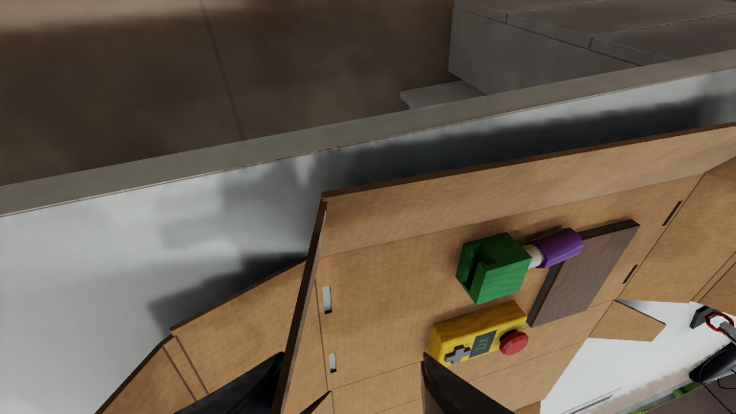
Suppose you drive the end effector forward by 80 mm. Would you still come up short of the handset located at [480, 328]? Yep
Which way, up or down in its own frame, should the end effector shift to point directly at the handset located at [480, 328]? down
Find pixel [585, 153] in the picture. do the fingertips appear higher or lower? Lower
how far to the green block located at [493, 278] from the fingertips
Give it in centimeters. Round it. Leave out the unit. 10
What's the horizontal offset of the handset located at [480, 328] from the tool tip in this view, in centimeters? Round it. 9 right
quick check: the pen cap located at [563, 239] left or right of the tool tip right
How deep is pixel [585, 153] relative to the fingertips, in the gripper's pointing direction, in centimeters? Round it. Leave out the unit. 4
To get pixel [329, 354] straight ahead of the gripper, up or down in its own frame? down
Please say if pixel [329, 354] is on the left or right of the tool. left
